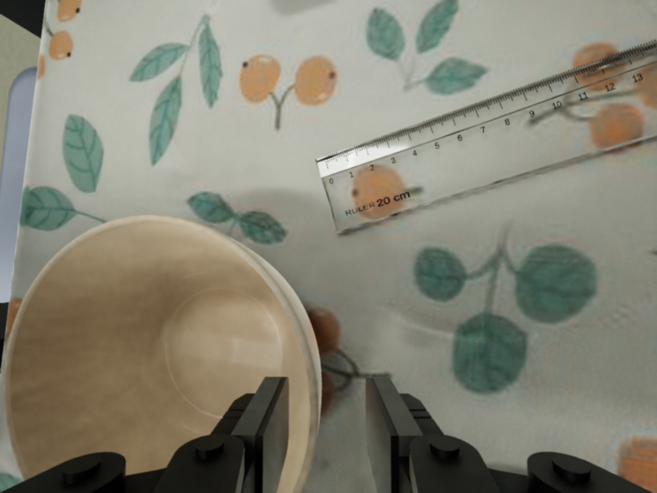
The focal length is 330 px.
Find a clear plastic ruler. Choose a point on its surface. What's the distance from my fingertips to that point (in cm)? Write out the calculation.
Where the fingertips would meet: at (327, 419), depth ≈ 9.6 cm
Clear plastic ruler: at (614, 102), depth ≈ 13.4 cm
Ahead = object depth − fingertip depth = 13.4 − 9.6 = 3.8 cm
Right of the fingertips ≈ 11.5 cm
Down from the fingertips ≈ -10.7 cm
Distance = √(ahead² + right² + down²) = √(3.8² + 11.5² + (-10.7)²) = 16.2 cm
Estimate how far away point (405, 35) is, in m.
0.155
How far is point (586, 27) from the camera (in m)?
0.139
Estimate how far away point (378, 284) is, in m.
0.154
